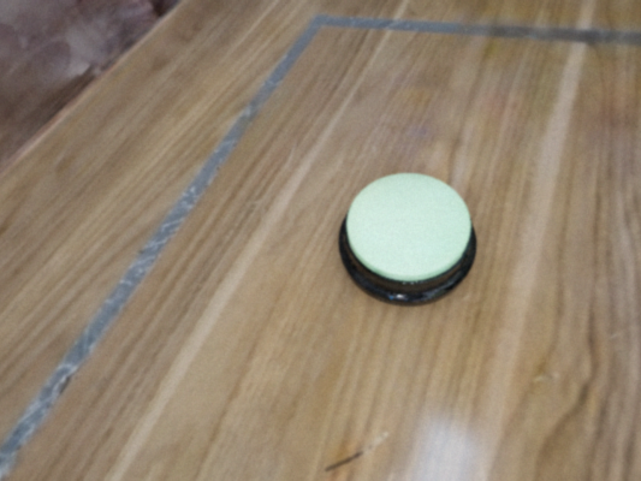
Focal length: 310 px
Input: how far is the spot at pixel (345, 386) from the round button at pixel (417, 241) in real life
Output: Roughly 0.093 meters in a straight line.
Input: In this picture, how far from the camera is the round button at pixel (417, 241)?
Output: Around 0.173 meters.
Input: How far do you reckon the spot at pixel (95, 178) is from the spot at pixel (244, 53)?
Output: Around 0.216 meters, point to point.
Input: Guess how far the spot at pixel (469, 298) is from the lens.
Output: The spot at pixel (469, 298) sits about 0.187 meters away.
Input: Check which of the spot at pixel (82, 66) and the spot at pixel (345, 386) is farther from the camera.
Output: I'd go with the spot at pixel (82, 66).
